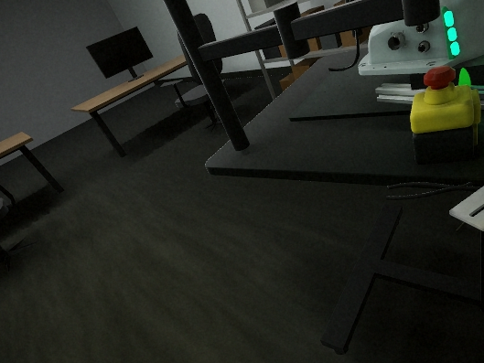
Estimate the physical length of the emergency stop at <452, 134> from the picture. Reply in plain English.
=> It comes to about 4.6 in.
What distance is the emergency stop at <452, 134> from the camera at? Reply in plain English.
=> The camera is 14.9 in from the emergency stop at <452, 134>.
